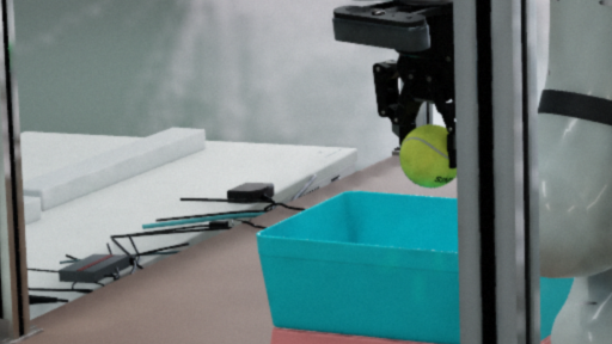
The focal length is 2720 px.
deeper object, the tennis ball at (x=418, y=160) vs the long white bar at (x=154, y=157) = long white bar
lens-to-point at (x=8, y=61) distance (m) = 3.26
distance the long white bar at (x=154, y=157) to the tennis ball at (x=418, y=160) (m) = 1.51
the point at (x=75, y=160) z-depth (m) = 4.43
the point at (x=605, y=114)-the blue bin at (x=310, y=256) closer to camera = point at (x=605, y=114)
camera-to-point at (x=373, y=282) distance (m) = 2.86
